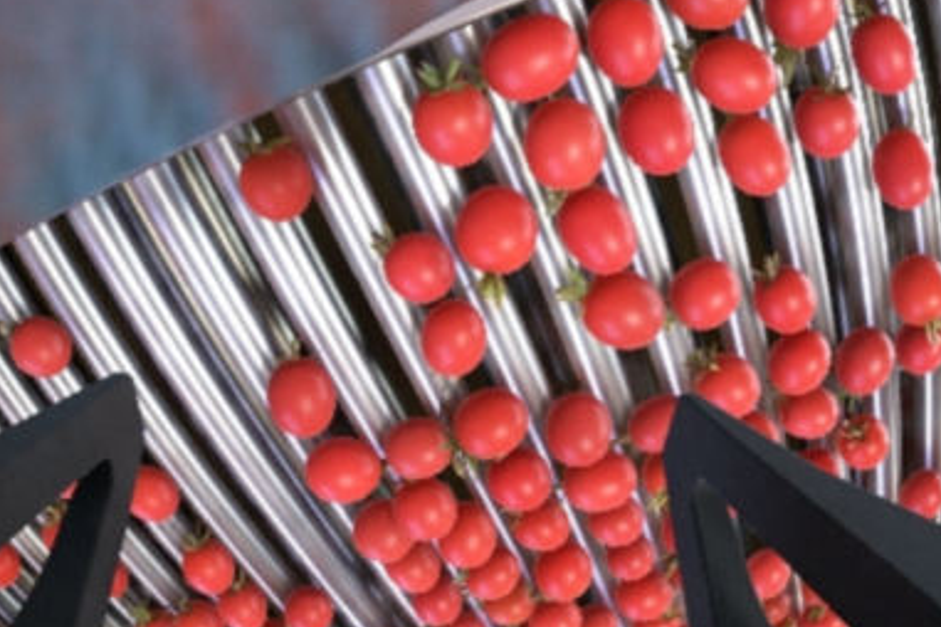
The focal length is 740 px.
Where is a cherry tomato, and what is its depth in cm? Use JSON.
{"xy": [460, 329], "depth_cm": 25.5}
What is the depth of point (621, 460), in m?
0.29
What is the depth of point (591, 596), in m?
0.43
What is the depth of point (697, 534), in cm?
10.1
